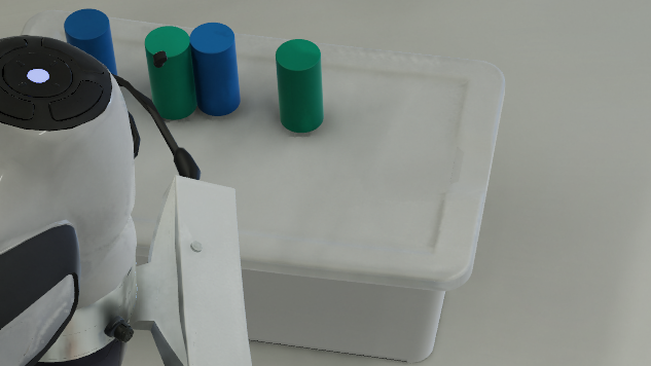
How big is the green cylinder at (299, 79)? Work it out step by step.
True size ~ 6.5 cm
Edge pixels: (297, 39), (302, 132)
Size in the image = sqrt((302 - 297)**2 + (132 - 39)**2) = 93 px
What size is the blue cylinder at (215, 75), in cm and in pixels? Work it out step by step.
True size ~ 6.5 cm
Edge pixels: (210, 22), (220, 116)
Size in the image = sqrt((220 - 210)**2 + (116 - 22)**2) = 95 px
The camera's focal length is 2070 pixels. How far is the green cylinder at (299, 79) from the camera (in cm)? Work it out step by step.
Depth = focal length * true size / size in the image = 2070 * 6.5 / 93 = 144.7 cm
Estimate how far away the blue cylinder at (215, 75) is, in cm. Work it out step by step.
Depth = focal length * true size / size in the image = 2070 * 6.5 / 95 = 141.6 cm
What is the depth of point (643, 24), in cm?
165.2
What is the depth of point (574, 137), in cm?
156.6
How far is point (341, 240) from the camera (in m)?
1.326
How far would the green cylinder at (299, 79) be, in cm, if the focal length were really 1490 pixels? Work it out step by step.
Depth = focal length * true size / size in the image = 1490 * 6.5 / 93 = 104.1 cm
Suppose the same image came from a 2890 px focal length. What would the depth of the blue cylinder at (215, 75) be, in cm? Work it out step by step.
Depth = focal length * true size / size in the image = 2890 * 6.5 / 95 = 197.7 cm
